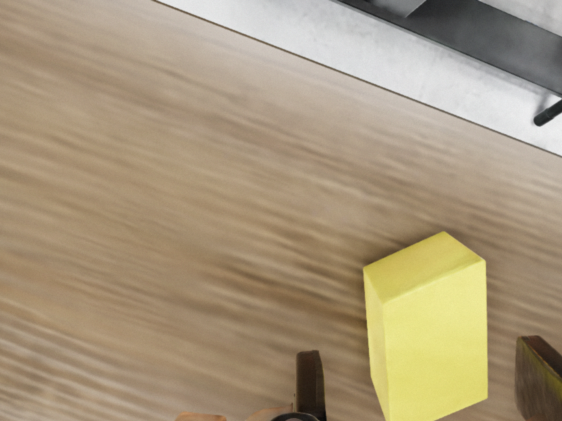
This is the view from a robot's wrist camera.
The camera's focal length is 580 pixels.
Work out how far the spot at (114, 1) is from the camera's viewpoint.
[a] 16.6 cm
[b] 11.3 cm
a

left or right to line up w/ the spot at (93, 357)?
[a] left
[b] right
a

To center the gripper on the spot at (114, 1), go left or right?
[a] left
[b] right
a

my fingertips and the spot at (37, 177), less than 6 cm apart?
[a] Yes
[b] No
b

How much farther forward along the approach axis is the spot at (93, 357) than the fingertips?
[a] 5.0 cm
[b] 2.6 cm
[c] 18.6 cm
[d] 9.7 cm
b

